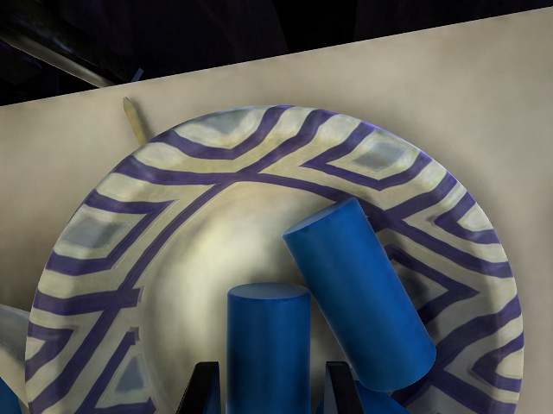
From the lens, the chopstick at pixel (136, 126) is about 15 centimeters away.
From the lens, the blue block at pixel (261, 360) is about 10 centimeters away.
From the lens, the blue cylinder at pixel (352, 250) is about 11 centimeters away.
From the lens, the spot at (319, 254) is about 11 centimeters away.
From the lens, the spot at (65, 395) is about 10 centimeters away.
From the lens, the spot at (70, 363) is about 10 centimeters away.
